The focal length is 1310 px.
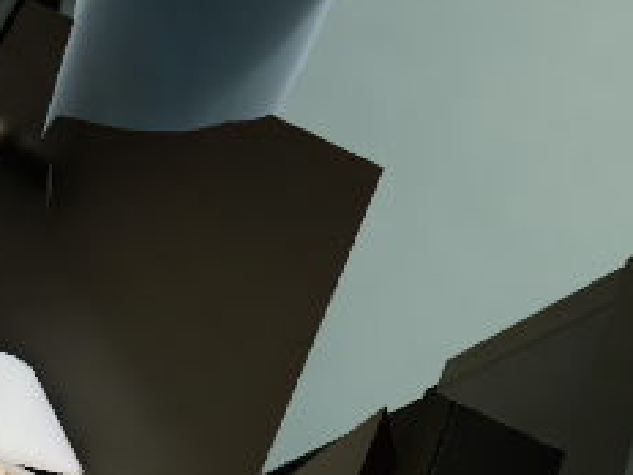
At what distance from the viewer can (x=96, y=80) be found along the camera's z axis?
538 millimetres

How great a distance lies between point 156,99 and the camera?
472 millimetres

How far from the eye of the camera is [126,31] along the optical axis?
507 millimetres

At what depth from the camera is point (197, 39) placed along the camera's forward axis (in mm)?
445

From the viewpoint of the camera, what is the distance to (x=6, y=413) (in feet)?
2.575

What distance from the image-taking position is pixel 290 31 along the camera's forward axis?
370 millimetres

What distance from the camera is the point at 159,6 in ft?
1.560

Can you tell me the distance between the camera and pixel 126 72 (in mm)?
505

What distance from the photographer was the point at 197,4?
445mm
